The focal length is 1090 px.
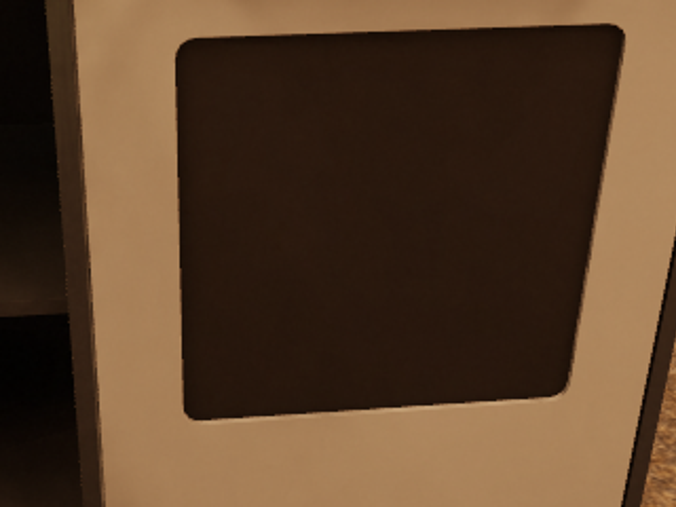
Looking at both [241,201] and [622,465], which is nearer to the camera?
[241,201]

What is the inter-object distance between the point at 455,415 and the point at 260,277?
0.138 meters

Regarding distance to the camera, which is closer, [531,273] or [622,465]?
[531,273]

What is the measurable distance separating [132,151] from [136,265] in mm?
59

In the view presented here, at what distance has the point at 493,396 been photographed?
596mm

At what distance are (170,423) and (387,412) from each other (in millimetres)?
115

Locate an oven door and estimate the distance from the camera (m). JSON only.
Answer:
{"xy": [406, 195], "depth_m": 0.527}

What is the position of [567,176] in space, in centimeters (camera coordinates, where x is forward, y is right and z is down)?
(54.0, 11.0, -3.8)

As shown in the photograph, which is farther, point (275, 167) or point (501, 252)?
point (501, 252)

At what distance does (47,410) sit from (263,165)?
311 mm

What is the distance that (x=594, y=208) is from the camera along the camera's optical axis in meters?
0.551

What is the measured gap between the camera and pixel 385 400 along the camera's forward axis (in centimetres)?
58.4

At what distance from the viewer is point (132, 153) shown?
0.485m

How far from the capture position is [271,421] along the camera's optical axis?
1.879ft

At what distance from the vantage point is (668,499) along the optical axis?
2.410 feet

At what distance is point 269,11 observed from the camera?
18.37 inches

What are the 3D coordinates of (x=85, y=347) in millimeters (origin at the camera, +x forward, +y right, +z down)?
(530, -124, 46)

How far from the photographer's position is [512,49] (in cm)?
50.1
